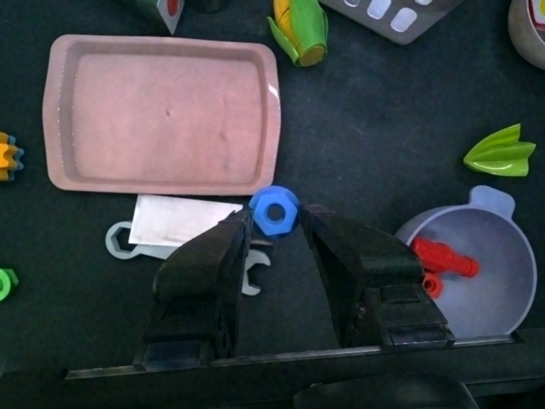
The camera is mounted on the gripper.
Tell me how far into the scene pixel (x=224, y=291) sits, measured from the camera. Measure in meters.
Approx. 0.109 metres.
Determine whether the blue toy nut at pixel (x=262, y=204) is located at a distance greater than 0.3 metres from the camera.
Nope.
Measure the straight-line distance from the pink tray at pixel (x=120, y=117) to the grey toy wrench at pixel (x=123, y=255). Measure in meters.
Approx. 0.137 metres.
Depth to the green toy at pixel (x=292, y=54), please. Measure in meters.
Approx. 0.223 metres.
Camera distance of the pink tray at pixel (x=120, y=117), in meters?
Approx. 0.240 metres.
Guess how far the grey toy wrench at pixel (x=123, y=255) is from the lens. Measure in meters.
Approx. 0.234 metres.
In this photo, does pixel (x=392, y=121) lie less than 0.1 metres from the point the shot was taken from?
Nope.
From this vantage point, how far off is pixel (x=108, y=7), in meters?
Approx. 0.242 metres.
